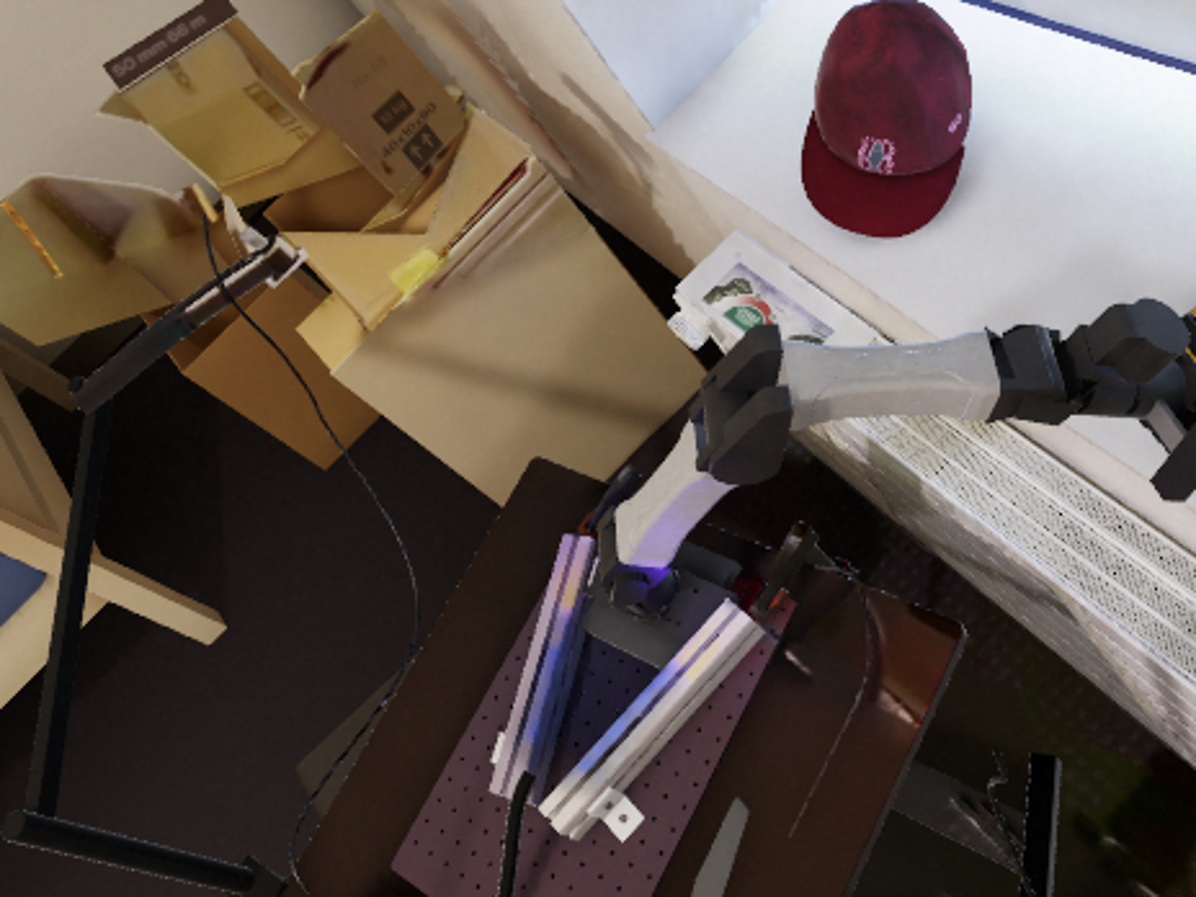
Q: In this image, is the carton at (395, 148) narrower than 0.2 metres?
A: yes
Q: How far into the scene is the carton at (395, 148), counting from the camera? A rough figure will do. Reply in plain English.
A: The depth of the carton at (395, 148) is 2.0 metres.
